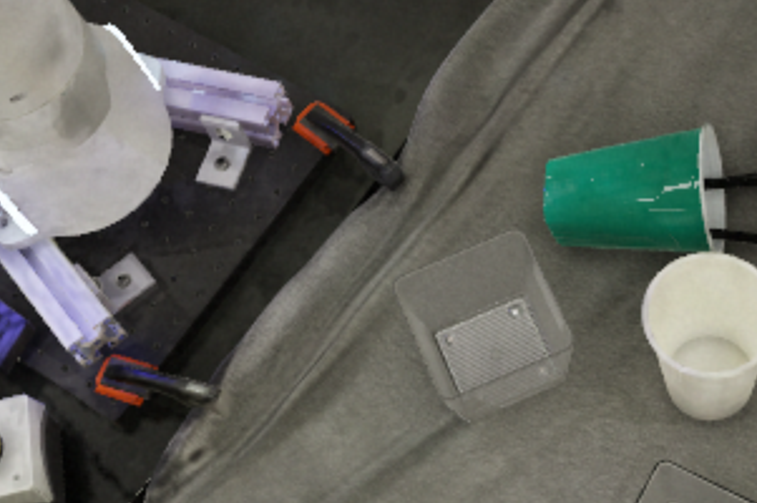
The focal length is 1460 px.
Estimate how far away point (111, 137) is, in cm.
106.4
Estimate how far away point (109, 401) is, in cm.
108.9
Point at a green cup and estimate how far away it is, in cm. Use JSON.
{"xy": [677, 204], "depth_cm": 102.0}
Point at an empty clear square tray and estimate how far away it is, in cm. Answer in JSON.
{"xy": [438, 298], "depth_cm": 105.7}
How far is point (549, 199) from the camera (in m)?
1.062
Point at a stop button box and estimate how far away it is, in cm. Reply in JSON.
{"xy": [13, 489], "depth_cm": 101.7}
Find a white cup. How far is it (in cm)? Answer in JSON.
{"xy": [710, 318], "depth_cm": 102.4}
